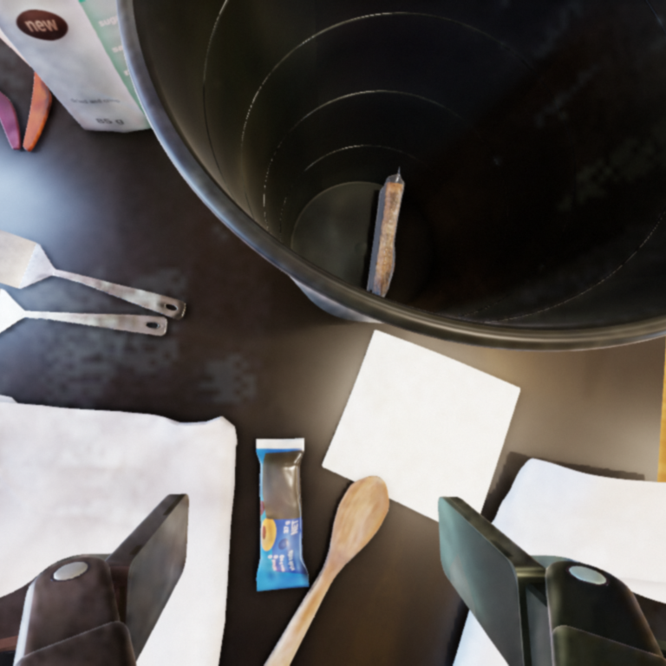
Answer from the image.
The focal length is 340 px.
Q1. How far do I need to slide sideways to line up with the white napkin near (440, 444)?
A1. My estimate is 14.7 cm right.

Q2. Distance the end effector must still advance to draw even with the brown snack bar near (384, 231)?
A2. Around 22.2 cm forward.

Q3. Would a 10 cm advance of the TCP along its approach vector fall short of the wooden spoon near (353, 525)? Reply YES or NO.
A3. YES

Q4. Are my finger tips less than 11 cm off from the small blue packet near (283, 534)? Reply YES or NO.
A4. NO

Q5. To point directly at the wooden spoon near (353, 525), which way does the arm need to shift in the wrist camera view, upward or downward?
A5. Shift down, then it points at the wooden spoon near (353, 525).

Q6. Could you work out how far sideways the hand must move to line up with the wooden spoon near (353, 525)?
A6. That's 5.2 cm right.

